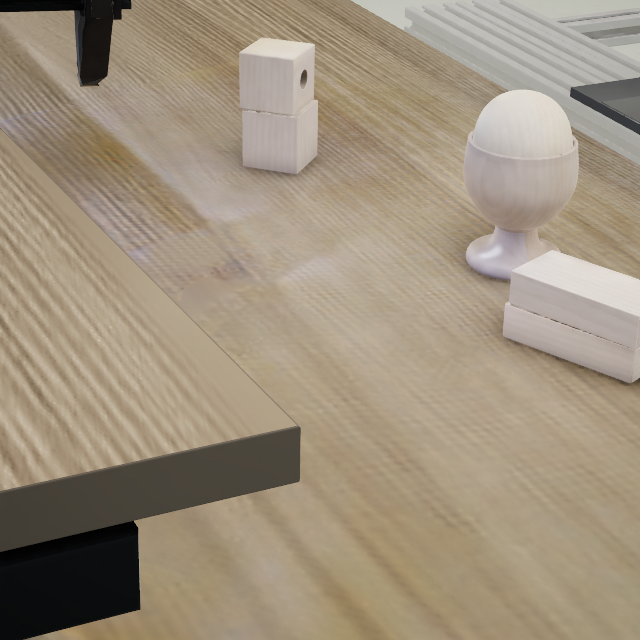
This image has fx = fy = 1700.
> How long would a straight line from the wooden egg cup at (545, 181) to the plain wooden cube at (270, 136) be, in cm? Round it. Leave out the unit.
18
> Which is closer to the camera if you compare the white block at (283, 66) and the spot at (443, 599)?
spot at (443, 599)
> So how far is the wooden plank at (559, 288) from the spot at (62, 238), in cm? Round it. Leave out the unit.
28
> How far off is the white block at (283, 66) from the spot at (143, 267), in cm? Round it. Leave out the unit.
14
